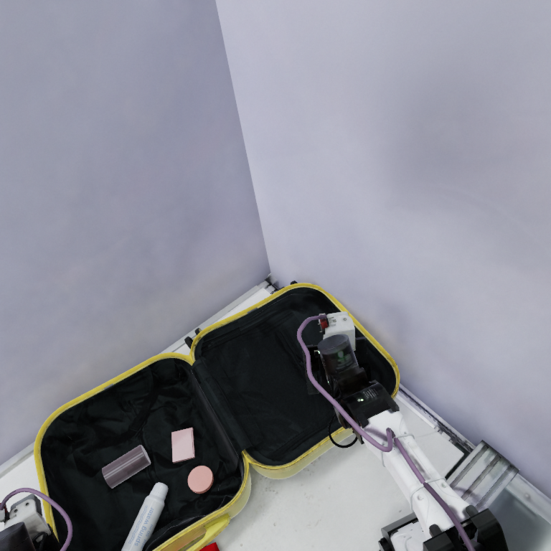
Where along the depth axis is the point at <286, 16>, counting from the camera? Reply in plain English.
76.9 cm.

Where along the depth axis is the flat pink box at <181, 445>, counting from the camera? Reply in plain English.
109.4 cm.

Where along the depth axis is the white bottle at <156, 509>, counting from the camera? Reply in plain English.
98.2 cm.

Where along the depth axis is the point at <92, 57>, counting from the camera? Reply in plain English.
80.1 cm.

Where along the depth axis is the point at <233, 437>, counting from the camera? Reply in plain English.
98.6 cm.

Where along the depth axis is the point at <406, 376>, counting from the camera? Reply in plain English.
116.0 cm.

Depth check: which is nearer the camera, the point at <255, 263> or the point at <2, 274>? Reply in plain English.
the point at <2, 274>

At what distance from the camera does the point at <436, 196> appear? Reply in plain English.
That's 74.0 cm.

